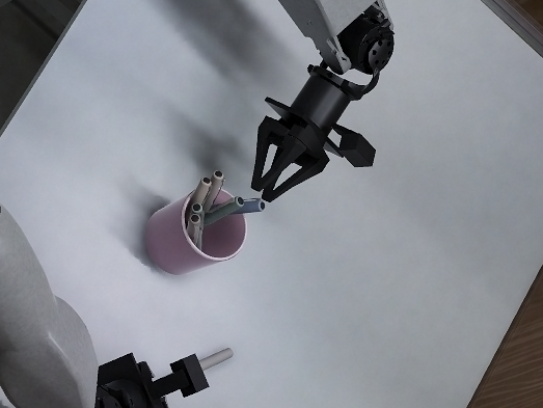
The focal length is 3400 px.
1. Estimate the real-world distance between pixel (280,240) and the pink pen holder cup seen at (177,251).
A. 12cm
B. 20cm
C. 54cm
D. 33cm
B
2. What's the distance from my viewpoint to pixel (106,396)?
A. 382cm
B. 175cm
A
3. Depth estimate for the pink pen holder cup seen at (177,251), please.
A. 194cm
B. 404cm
B
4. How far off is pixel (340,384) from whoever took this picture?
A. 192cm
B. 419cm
B
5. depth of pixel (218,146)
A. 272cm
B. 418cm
B
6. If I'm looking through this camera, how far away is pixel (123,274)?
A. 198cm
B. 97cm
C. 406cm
C
